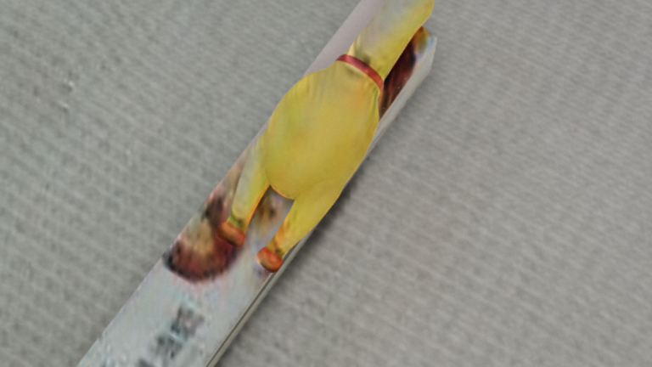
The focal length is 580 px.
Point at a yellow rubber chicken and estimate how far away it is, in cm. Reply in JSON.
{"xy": [309, 114], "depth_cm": 24.2}
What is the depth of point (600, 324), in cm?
28.5
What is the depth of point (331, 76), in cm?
24.9
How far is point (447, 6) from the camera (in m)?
0.33
